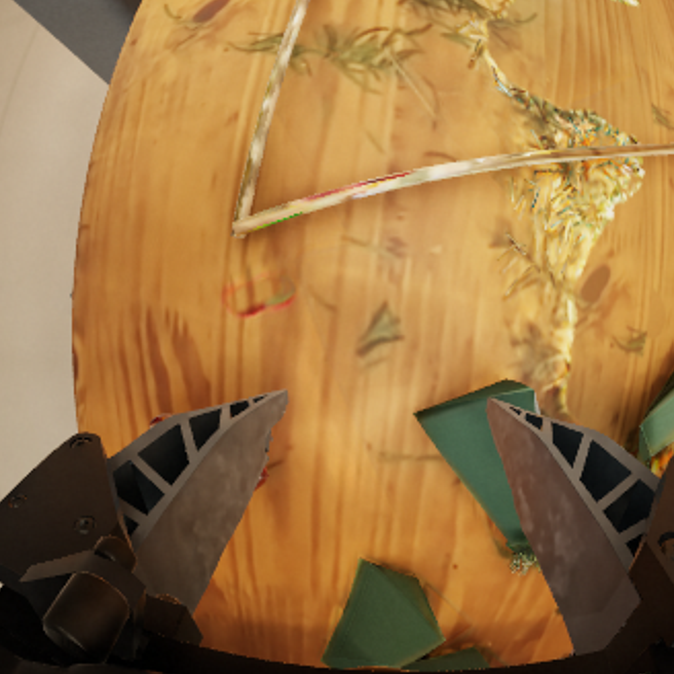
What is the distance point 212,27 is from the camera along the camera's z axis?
0.14m

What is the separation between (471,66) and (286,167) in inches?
3.82

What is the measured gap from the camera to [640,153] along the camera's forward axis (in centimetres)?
13.4

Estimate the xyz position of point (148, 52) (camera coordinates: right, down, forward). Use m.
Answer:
(-0.096, -0.138, 0.146)

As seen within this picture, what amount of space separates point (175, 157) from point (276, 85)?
0.05 m

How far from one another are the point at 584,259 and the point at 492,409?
0.10 metres

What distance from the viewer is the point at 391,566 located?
17.1 cm

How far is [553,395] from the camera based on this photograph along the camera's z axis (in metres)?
0.16

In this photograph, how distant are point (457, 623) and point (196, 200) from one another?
252 mm

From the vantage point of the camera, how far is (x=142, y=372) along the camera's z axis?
0.531 ft

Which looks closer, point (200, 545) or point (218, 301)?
point (200, 545)

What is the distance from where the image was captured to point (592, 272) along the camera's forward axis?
0.16m

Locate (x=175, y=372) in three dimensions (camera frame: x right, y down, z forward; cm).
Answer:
(-7.0, 1.4, 16.2)

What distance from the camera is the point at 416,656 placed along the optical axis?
13.6 cm

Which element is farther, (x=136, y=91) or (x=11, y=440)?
(x=11, y=440)

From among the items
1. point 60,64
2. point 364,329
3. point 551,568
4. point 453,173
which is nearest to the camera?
point 551,568

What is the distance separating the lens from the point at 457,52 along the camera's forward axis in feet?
0.48
